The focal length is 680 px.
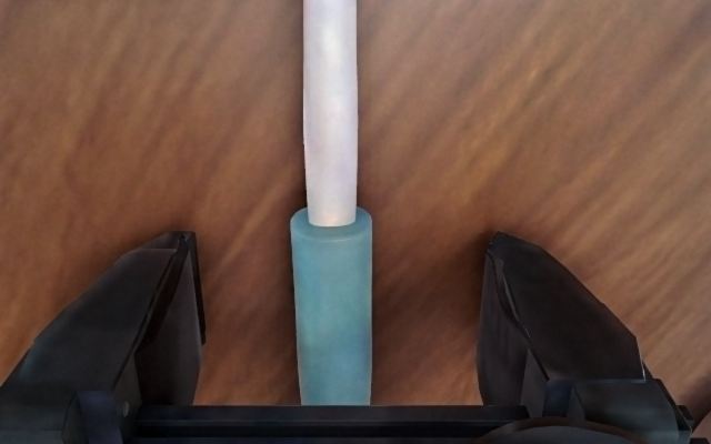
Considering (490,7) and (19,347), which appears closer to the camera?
(490,7)

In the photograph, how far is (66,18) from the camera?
108mm

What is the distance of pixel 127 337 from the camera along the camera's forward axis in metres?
0.094

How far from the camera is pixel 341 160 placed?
101 mm

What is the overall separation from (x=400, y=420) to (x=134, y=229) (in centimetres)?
6.3

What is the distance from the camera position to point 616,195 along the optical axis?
125 mm

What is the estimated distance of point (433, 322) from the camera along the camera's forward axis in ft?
0.449

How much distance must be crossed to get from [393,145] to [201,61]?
3.6 centimetres

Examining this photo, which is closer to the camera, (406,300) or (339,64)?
(339,64)

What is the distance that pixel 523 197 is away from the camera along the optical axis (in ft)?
0.410

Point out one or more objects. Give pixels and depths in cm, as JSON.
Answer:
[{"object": "white skimmer", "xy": [326, 220], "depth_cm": 10.7}]

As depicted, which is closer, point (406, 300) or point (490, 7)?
point (490, 7)

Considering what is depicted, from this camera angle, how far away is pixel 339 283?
110 mm

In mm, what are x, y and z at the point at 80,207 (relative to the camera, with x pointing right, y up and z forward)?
(-50, 3, 123)

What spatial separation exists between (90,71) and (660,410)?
0.099 m

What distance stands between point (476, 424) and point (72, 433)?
0.171 ft

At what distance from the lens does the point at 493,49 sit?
11.3 cm

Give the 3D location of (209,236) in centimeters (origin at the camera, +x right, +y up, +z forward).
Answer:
(-2.7, -0.3, 12.7)
